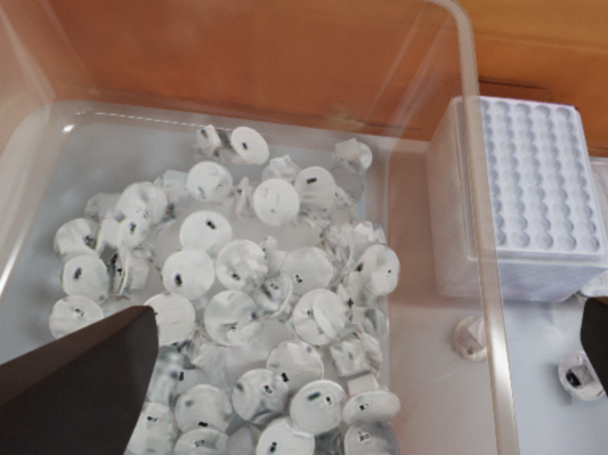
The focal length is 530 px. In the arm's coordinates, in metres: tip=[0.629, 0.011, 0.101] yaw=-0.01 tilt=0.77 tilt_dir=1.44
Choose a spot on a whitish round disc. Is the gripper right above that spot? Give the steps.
Whitish round disc: at (233, 307)
Where the gripper would land: (298, 423)
Offset right in the picture ≈ -0.039 m
Offset up in the picture ≈ 0.067 m
Picture right, in the arm's axes = (cos(yaw), sin(yaw)) = (cos(-0.01), sin(-0.01)) = (1.000, -0.010)
Picture up, in the arm's axes = (-sin(yaw), cos(yaw)) = (0.010, 1.000)
Move = offset right × picture right + offset up × picture up = -0.039 × (1.000, -0.010) + 0.067 × (0.010, 1.000) = (-0.038, 0.067) m
Target = tip + move = (0.629, 0.011) + (-0.038, 0.067) = (0.591, 0.078) m
Distance to move = √((-0.038)² + 0.067²) = 0.077 m
Lined up (within 0.02 m)? 0.077 ≥ 0.02, so no
